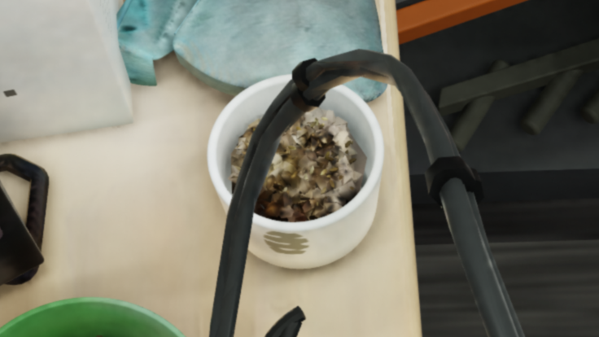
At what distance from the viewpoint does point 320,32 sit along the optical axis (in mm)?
661

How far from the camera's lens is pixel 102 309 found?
1.831ft

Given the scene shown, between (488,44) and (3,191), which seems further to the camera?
(488,44)

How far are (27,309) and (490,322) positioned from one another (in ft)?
1.48

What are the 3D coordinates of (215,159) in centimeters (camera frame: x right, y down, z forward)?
(-3.9, -0.4, 59.2)

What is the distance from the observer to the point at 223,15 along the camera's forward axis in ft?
2.14

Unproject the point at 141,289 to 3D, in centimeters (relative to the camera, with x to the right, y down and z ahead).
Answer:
(-7.7, 5.9, 62.6)

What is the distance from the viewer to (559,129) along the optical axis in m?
1.71

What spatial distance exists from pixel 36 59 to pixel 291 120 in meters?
0.28

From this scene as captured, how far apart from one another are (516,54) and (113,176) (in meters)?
1.20

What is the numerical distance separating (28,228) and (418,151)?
1.11 metres

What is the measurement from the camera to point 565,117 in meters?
1.72

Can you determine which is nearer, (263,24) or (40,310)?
(40,310)

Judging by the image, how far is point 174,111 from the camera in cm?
66.9

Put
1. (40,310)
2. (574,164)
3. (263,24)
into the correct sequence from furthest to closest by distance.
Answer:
(574,164) > (263,24) > (40,310)

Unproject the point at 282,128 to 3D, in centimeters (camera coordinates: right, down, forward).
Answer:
(-0.5, -1.1, 35.6)

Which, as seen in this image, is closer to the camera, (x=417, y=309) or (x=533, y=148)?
(x=417, y=309)

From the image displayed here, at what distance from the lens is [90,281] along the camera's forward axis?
629mm

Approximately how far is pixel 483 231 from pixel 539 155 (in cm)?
149.6

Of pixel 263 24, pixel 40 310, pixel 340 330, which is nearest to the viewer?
pixel 40 310

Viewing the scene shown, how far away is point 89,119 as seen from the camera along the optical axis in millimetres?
656

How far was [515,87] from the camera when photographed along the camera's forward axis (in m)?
1.71

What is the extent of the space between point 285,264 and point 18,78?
15.6 cm
